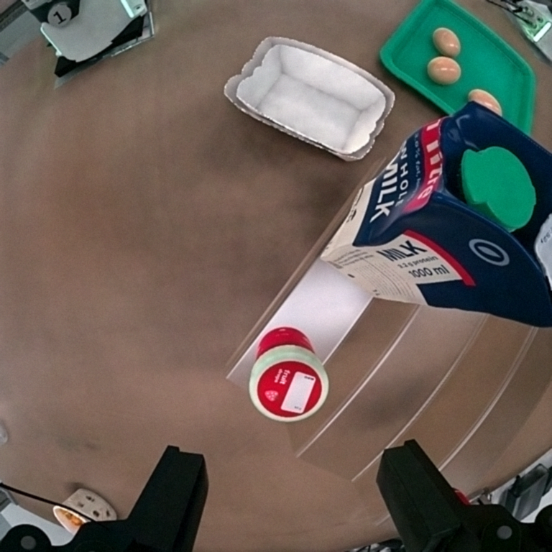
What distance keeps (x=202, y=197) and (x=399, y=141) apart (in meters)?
0.244

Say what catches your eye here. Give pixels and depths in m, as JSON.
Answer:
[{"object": "brown egg", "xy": [443, 65], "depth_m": 0.229}, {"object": "white snack box", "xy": [330, 90], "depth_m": 0.267}]

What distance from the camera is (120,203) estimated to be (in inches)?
11.05

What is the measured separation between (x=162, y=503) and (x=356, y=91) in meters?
0.368

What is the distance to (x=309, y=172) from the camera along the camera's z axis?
27.9cm

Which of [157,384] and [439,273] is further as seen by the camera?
[157,384]

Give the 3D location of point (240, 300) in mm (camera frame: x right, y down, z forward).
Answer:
(-38, 26, 285)

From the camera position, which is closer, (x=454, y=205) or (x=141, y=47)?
(x=454, y=205)

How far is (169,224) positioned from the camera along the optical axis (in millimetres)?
282

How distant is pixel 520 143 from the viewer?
61 mm

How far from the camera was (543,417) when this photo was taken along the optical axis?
293mm

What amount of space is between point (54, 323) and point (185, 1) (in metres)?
0.552

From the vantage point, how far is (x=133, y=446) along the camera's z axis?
29.4 cm

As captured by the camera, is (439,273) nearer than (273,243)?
Yes

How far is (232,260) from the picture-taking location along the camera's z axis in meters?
0.283

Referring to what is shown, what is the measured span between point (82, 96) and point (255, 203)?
0.340 metres

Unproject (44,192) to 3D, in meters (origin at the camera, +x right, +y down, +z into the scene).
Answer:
(-0.339, -0.123, 0.280)

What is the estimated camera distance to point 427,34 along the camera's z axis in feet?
0.862
